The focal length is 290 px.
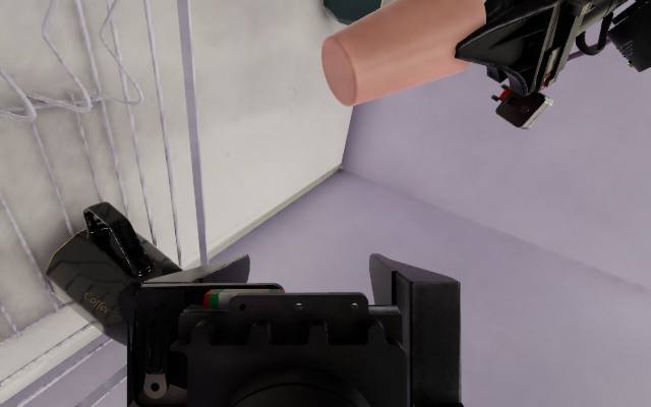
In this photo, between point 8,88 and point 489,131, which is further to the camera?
point 489,131

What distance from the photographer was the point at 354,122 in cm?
87.2

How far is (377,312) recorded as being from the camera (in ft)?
0.347

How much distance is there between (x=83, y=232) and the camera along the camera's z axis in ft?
0.876

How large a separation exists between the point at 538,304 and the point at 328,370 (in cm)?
64.7

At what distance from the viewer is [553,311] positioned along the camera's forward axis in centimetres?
56.1

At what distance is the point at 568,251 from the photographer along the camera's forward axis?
2.405 feet

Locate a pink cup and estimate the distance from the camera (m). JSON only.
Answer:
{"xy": [355, 65], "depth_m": 0.232}

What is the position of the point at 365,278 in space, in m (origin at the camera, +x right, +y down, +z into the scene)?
(0.076, 0.141, 0.550)

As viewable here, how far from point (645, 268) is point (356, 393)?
36.68 inches

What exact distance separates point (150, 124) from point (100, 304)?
0.186m

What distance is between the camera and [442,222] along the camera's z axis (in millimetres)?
776

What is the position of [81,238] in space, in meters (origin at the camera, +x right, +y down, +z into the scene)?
(-0.219, 0.032, 0.262)

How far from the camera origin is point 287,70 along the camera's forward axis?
1.603 feet

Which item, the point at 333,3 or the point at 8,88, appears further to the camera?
the point at 333,3

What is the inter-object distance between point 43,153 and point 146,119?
0.347ft

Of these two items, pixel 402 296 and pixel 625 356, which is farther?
pixel 625 356

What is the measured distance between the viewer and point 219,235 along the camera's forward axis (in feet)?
1.632

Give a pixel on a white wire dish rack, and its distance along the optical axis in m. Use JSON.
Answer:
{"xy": [71, 102], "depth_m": 0.225}
